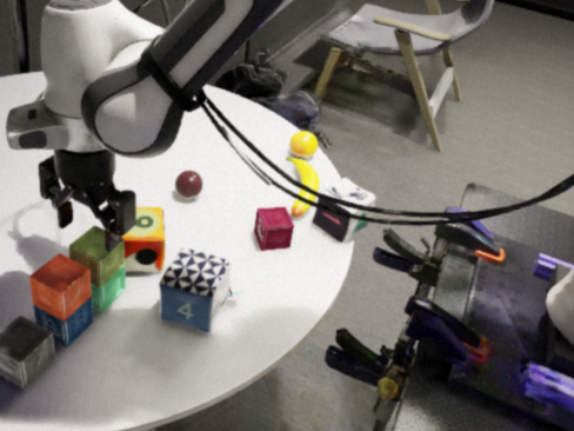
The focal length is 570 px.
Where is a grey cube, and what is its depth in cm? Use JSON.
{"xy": [22, 349], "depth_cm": 72.1}
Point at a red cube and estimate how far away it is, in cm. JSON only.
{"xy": [277, 231], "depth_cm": 99.3}
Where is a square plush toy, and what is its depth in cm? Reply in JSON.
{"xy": [185, 284], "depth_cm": 81.0}
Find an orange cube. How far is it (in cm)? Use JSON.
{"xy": [65, 293], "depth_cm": 74.7}
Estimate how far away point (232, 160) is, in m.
1.225
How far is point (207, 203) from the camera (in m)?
1.095
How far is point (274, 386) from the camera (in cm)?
162.6
